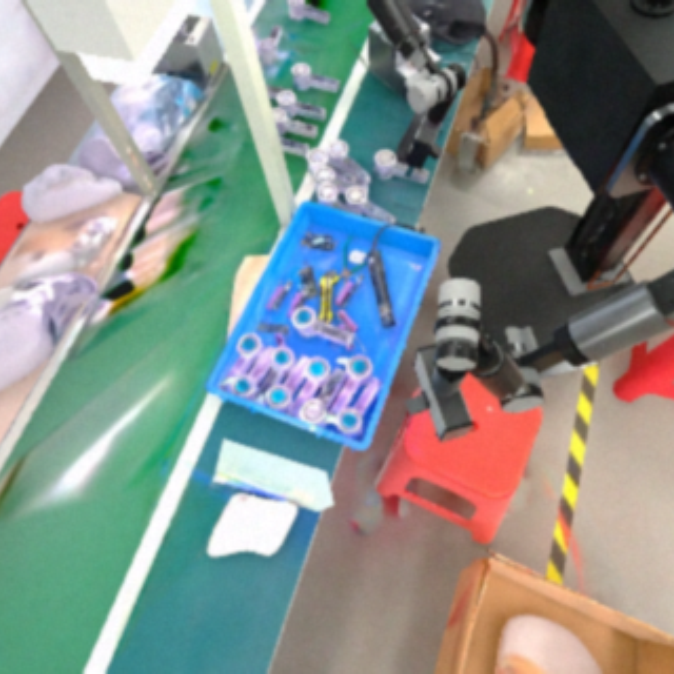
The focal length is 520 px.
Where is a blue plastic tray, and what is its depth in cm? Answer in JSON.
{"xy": [411, 258], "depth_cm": 130.2}
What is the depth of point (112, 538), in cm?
112.6
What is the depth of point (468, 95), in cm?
236.1
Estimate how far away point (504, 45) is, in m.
2.551
